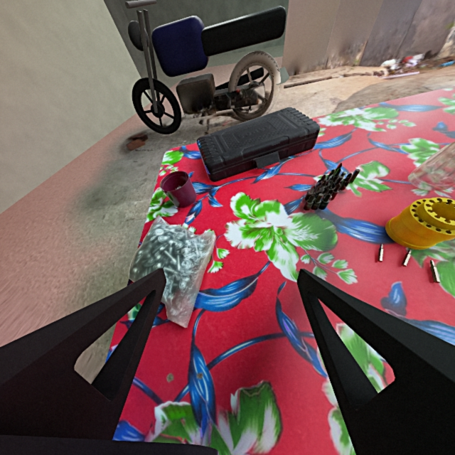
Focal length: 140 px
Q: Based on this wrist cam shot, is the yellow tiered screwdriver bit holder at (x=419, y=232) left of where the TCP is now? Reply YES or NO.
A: NO
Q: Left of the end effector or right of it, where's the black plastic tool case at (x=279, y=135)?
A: right
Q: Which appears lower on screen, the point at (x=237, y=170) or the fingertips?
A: the fingertips
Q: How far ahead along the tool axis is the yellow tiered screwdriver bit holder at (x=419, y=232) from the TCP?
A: roughly 7.1 cm
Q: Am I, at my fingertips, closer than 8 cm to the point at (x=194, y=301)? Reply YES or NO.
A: NO
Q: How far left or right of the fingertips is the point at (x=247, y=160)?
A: right by 3.2 cm
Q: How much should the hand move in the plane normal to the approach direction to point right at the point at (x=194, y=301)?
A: left by 4.8 cm / down by 9.7 cm
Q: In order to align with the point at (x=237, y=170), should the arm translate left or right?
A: right
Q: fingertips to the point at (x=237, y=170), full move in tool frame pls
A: right by 1.3 cm / up by 4.8 cm / forward by 25.0 cm
